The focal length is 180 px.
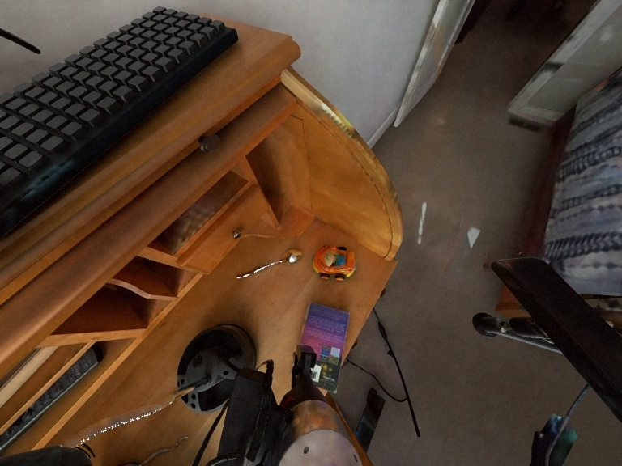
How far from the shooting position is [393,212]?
1.159 ft

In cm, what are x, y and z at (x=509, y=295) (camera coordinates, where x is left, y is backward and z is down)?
(-114.0, -103.0, 36.0)

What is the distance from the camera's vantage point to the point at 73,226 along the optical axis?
15.8 cm

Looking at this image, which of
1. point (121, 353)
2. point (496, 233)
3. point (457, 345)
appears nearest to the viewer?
point (121, 353)

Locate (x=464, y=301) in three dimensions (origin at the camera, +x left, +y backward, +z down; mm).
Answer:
(-959, -1122, 427)

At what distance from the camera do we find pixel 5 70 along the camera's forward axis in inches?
8.49

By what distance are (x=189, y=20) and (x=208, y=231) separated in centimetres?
29.8

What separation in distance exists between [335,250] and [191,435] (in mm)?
535

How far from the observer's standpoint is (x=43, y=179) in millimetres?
142

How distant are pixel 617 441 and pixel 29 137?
6.872 ft

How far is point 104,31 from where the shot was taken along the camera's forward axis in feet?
0.841

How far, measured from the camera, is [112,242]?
7.46 inches

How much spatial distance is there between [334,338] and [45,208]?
484 millimetres

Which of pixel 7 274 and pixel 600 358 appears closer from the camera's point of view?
pixel 7 274

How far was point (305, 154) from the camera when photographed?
0.374 meters

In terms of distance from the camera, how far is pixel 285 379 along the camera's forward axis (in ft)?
1.415

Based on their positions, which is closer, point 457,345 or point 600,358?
point 600,358
